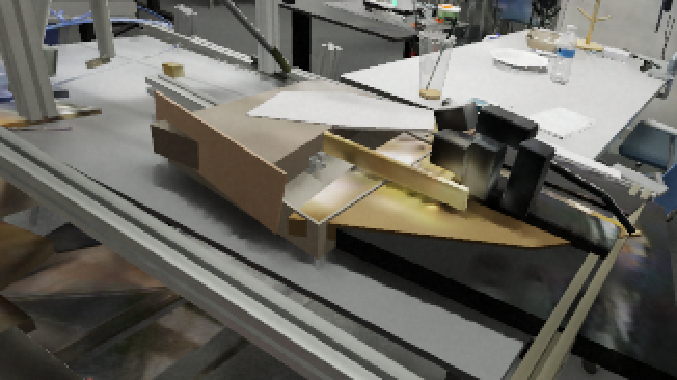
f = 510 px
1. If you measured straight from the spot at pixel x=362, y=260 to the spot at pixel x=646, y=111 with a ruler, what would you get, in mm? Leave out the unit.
2755
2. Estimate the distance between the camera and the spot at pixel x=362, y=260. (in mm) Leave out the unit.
746
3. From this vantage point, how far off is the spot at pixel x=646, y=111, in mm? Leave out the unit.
2735
